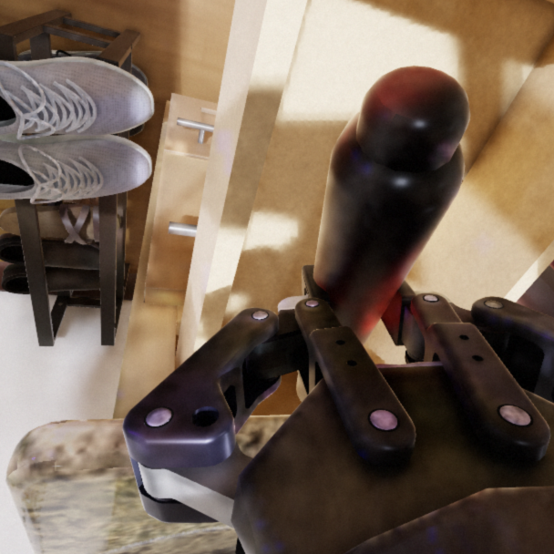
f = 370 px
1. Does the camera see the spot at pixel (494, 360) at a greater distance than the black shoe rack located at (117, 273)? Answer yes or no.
No
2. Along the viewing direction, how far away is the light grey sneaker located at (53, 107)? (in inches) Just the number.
18.4
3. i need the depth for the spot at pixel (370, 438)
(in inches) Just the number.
2.6
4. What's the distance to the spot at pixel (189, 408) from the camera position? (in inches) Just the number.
3.2
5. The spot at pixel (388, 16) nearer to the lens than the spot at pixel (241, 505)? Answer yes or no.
No
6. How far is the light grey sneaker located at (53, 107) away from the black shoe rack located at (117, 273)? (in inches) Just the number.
21.1
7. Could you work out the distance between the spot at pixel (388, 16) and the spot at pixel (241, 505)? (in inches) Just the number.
8.1
